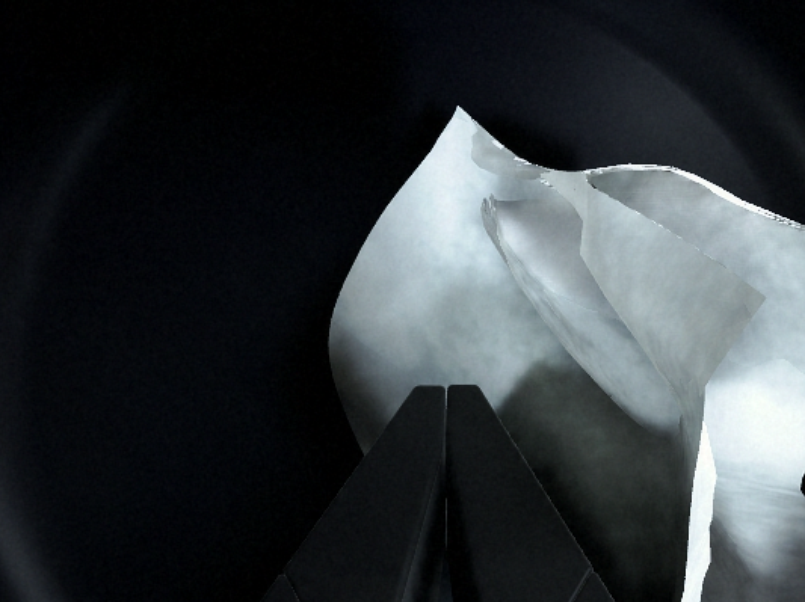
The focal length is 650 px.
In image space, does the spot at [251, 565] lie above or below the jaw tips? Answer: Below.
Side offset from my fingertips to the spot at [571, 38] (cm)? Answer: 2.7 centimeters to the right.
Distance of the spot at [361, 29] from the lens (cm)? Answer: 14.4 centimeters.
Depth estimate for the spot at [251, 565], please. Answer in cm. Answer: 13.3 centimeters.
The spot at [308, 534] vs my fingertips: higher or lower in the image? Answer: Lower.
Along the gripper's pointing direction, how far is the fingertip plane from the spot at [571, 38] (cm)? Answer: 8.6 centimeters.
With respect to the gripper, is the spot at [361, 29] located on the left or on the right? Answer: Left.
